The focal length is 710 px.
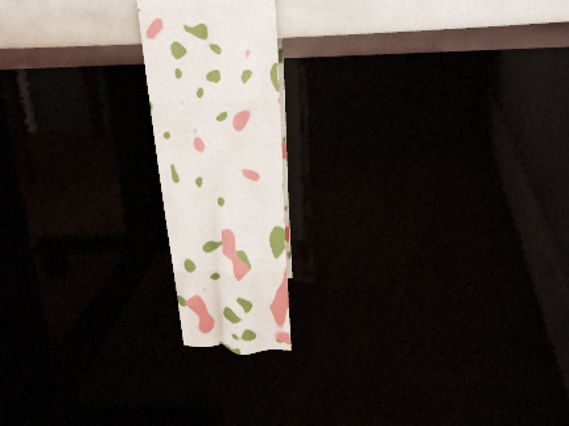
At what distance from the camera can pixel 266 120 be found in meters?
0.578

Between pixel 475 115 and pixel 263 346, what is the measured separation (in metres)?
0.275

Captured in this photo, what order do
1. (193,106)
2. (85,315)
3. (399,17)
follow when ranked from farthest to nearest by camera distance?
(85,315)
(193,106)
(399,17)

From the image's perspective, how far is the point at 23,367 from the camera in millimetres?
810

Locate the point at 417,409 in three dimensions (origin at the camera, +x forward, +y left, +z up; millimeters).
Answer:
(725, -132, -195)

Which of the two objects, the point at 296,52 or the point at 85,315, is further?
the point at 85,315

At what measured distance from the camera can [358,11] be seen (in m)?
0.542

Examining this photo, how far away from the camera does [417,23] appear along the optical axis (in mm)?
541

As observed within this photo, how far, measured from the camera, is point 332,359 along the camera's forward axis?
2.374 ft

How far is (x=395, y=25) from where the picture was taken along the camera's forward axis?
0.543m

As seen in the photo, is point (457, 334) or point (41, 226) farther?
point (41, 226)

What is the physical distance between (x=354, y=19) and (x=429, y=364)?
0.347 m

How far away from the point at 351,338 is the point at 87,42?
37.3 centimetres

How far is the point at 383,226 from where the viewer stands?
66.1cm

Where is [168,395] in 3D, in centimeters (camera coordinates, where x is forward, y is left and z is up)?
(78.2, 12.7, -19.8)

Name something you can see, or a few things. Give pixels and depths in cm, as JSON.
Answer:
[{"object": "tea towel", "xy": [186, 25], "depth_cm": 56.1}]

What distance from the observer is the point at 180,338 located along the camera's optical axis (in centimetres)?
75.2

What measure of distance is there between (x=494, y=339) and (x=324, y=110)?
0.880ft
